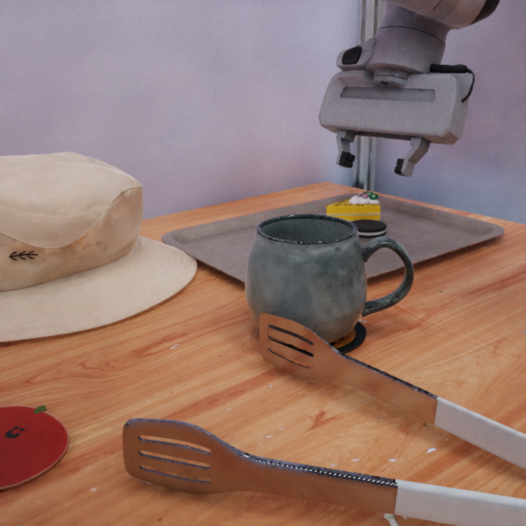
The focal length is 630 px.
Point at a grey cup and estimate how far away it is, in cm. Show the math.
Location: (304, 251)
Edges: (247, 262), (405, 296)
Size in the image = √((405 − 247)² + (296 − 262)²) = 162 px
True size ≈ 12.8 cm
Depth = focal length × true size ÷ size in the image = 630 × 12.8 ÷ 162 = 49.8 cm
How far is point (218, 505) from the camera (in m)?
0.333
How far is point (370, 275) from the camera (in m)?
0.614
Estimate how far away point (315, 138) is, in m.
1.030
